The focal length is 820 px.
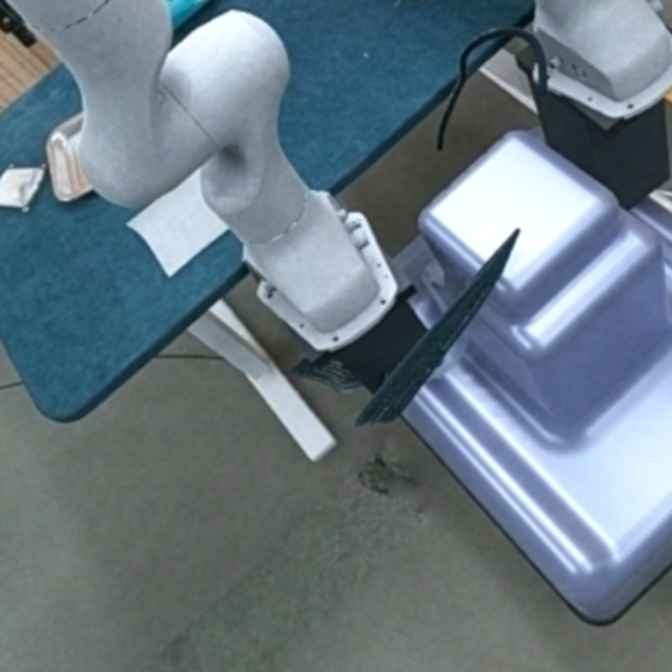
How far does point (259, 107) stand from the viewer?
0.88m

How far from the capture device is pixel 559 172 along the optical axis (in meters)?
1.05

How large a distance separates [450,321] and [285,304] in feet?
0.85

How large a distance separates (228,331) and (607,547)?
3.166 feet

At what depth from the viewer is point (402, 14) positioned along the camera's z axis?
1.33m

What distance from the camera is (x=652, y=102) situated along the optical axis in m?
1.05

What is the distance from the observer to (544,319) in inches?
41.61

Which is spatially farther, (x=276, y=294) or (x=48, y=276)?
(x=48, y=276)

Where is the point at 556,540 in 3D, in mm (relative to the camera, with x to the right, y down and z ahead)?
(331, 307, 1220)

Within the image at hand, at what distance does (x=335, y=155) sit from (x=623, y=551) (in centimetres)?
73.7

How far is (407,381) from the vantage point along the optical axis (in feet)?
3.31

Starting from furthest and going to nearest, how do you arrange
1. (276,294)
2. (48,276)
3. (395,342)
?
(48,276) > (395,342) > (276,294)

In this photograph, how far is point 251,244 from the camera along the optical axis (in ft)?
3.42

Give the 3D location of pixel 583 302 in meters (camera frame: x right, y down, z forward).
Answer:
(0.324, -0.044, 1.049)

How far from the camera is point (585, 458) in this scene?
1.27 meters

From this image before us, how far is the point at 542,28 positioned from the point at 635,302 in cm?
39.4

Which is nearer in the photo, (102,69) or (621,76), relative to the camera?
(102,69)

